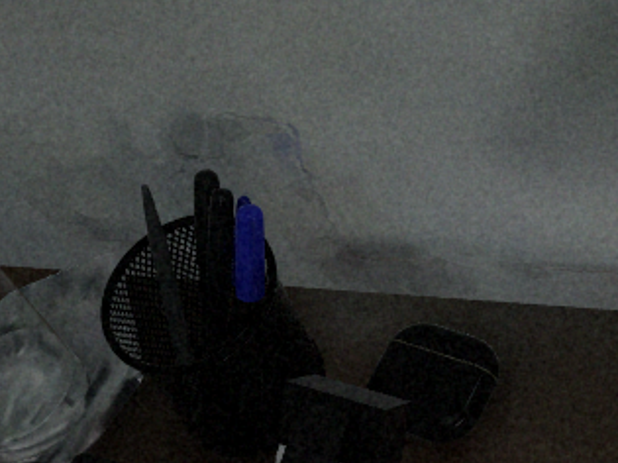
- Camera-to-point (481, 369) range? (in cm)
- 70.5 centimetres
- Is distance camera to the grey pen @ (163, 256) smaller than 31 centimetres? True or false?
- false
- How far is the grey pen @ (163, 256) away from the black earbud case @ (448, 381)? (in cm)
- 15.0 centimetres
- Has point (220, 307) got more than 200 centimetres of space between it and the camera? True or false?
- false
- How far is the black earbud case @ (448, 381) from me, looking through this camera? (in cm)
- 70.6 centimetres
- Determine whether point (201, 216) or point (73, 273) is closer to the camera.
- point (201, 216)
